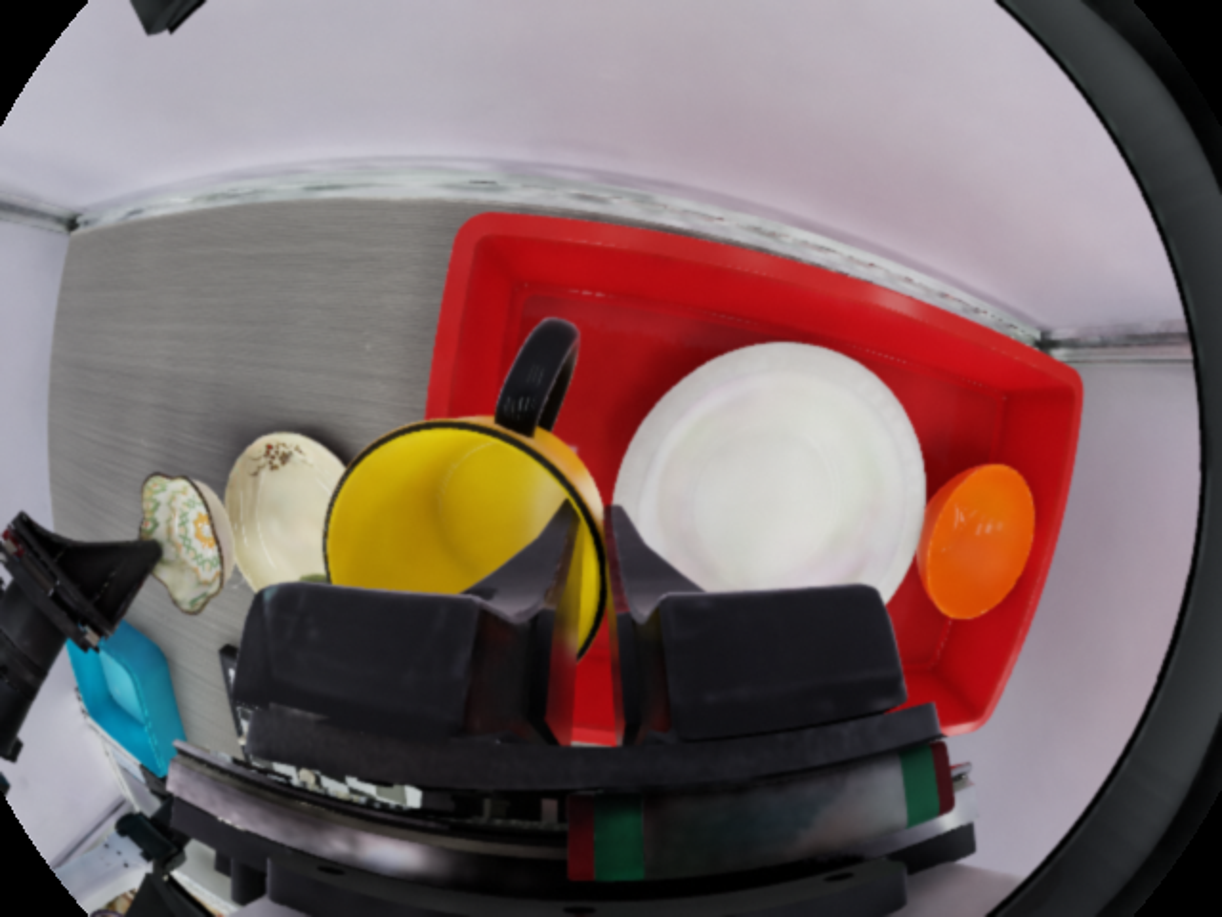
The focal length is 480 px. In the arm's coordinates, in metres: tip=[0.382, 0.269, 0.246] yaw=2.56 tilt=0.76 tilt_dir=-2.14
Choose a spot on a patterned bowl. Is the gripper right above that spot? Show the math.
Patterned bowl: at (189, 547)
Where the gripper would land: (602, 444)
Offset right in the picture ≈ -0.308 m
Offset up in the picture ≈ -0.067 m
Picture right, in the arm's axes = (cos(yaw), sin(yaw)) = (cos(2.56), sin(2.56)) = (-0.836, 0.549)
Picture up, in the arm's axes = (-sin(yaw), cos(yaw)) = (-0.549, -0.836)
Move = offset right × picture right + offset up × picture up = -0.308 × (-0.836, 0.549) + (-0.067) × (-0.549, -0.836) = (0.294, -0.113) m
Goal = tip + move = (0.382, 0.269) + (0.294, -0.113) = (0.676, 0.156) m
Distance to move = √(0.294² + (-0.113)²) = 0.315 m
Lined up (within 0.02 m)? 0.315 ≥ 0.02, so no
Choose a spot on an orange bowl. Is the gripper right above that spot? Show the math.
Orange bowl: at (990, 553)
Where the gripper would land: (602, 444)
Offset right in the picture ≈ 0.307 m
Offset up in the picture ≈ -0.082 m
Picture right, in the arm's axes = (cos(yaw), sin(yaw)) = (cos(2.56), sin(2.56)) = (-0.836, 0.549)
Picture up, in the arm's axes = (-sin(yaw), cos(yaw)) = (-0.549, -0.836)
Move = offset right × picture right + offset up × picture up = 0.307 × (-0.836, 0.549) + (-0.082) × (-0.549, -0.836) = (-0.212, 0.237) m
Goal = tip + move = (0.382, 0.269) + (-0.212, 0.237) = (0.170, 0.506) m
Distance to move = √((-0.212)² + 0.237²) = 0.318 m
Lined up (within 0.02 m)? 0.318 ≥ 0.02, so no
